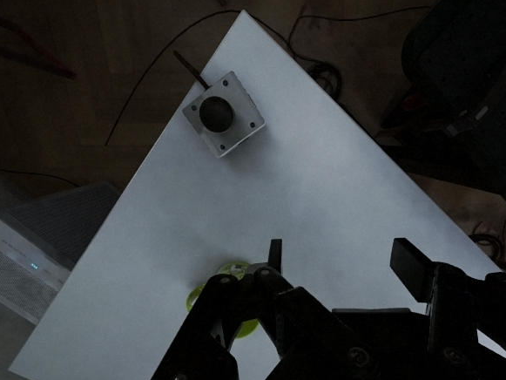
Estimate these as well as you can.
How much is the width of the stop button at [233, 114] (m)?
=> 0.080 m
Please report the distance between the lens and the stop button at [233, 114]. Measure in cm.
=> 26.7 cm
